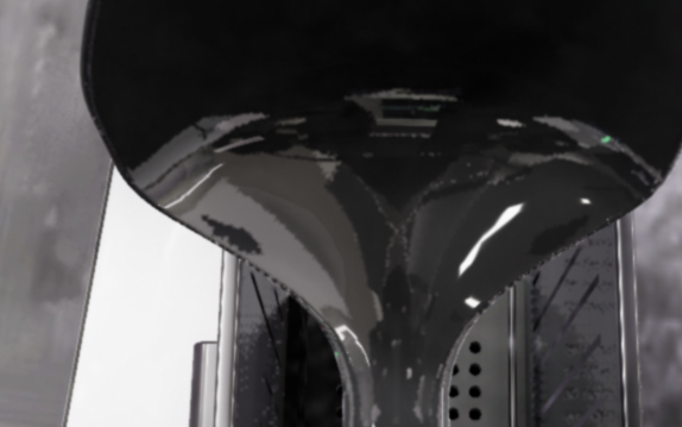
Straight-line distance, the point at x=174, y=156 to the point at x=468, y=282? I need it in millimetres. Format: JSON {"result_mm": 34}
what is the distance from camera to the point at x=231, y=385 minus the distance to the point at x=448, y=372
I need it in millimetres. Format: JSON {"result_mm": 45}
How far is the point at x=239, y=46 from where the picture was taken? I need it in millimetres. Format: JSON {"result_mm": 131}
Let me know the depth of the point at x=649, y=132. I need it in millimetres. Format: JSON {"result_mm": 130}
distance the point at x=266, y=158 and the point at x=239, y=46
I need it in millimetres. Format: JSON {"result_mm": 16}
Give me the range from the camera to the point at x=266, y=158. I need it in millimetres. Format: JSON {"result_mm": 142}
